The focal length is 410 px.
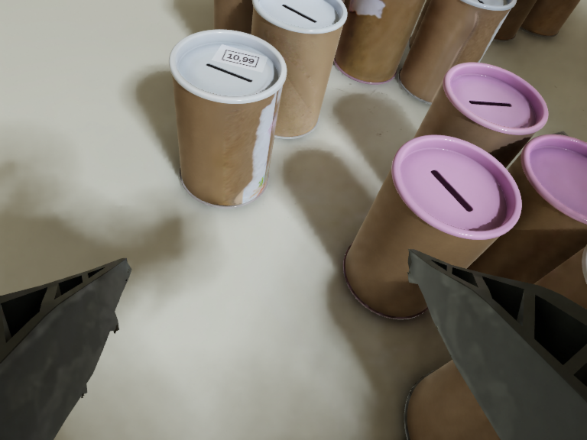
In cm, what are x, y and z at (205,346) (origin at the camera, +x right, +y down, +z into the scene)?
(-5.5, 7.9, 25.9)

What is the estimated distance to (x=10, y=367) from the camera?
6.9cm

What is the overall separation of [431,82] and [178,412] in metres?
0.374

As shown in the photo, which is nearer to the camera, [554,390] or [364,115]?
[554,390]

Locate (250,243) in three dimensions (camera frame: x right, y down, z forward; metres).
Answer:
(-0.032, 0.017, 0.308)

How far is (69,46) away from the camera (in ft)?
1.327

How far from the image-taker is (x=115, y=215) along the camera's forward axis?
0.996 feet

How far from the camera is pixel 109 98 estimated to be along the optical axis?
37.3 cm

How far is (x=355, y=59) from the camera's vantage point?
1.407 ft

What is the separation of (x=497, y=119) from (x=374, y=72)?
18.9 centimetres

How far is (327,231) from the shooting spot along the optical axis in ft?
1.068

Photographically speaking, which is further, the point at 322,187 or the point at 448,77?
the point at 322,187

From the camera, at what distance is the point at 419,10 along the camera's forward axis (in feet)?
1.298

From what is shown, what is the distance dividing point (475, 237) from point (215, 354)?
16.6 centimetres

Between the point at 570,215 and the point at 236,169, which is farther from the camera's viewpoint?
the point at 236,169

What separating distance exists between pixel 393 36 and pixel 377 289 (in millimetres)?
263

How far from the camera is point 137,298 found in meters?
0.270

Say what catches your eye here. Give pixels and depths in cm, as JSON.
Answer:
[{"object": "white lid tube", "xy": [219, 145], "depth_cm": 26.7}]
